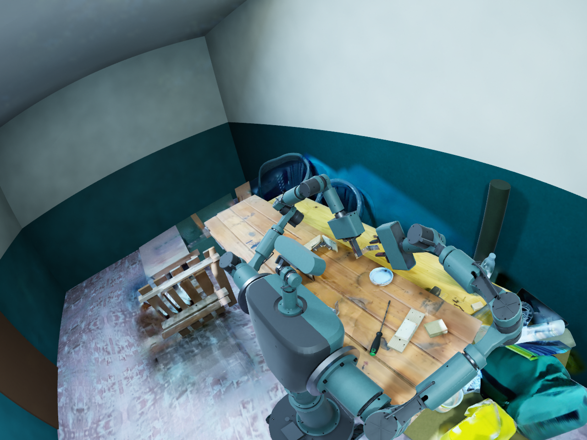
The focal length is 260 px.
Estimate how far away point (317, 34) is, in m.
1.651
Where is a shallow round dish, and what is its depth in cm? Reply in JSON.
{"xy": [377, 277], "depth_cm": 104.1}
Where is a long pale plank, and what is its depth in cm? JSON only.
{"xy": [399, 342], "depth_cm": 76.0}
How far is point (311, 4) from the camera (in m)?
1.512
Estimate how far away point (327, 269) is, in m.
1.150
